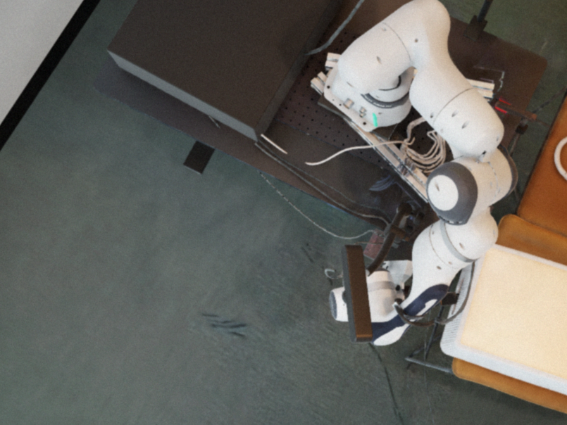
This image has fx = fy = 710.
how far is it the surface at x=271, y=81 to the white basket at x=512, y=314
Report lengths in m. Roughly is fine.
They're about 0.8 meters apart.
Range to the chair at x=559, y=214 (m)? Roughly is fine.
1.9 meters.
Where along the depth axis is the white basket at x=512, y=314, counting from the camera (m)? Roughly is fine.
Approximately 1.7 meters.
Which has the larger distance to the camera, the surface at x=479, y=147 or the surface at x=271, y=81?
The surface at x=271, y=81, by depth.
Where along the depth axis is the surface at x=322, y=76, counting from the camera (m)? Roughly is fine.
1.8 meters.
